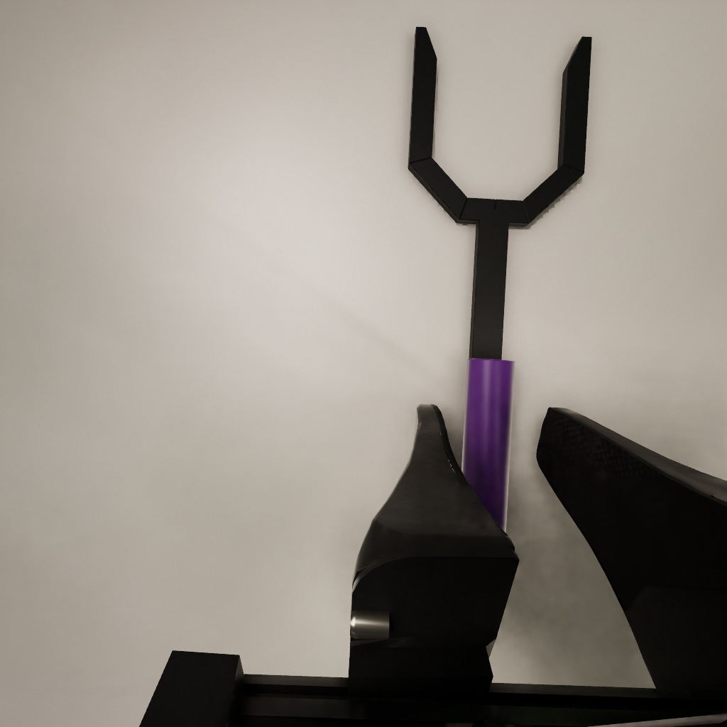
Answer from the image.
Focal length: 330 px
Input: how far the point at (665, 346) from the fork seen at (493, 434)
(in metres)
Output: 0.086
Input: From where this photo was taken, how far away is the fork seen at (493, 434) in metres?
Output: 0.121
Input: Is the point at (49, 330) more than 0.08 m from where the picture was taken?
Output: Yep.
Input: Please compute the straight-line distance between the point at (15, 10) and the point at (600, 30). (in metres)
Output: 0.237
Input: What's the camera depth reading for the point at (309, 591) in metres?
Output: 0.138
